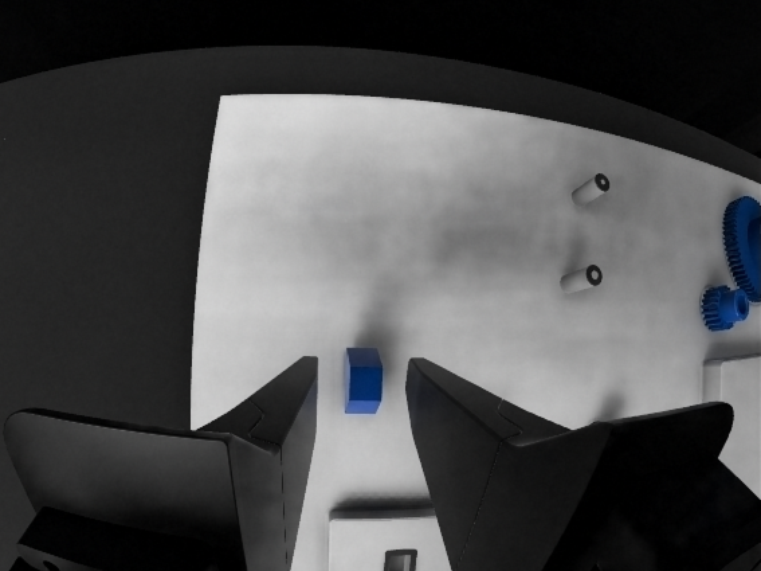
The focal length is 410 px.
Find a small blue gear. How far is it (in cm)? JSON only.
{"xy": [716, 311], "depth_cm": 13.5}
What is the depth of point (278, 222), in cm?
14.7
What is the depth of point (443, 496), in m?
0.08
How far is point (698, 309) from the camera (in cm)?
14.6
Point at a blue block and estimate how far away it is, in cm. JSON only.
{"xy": [360, 391], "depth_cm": 11.3}
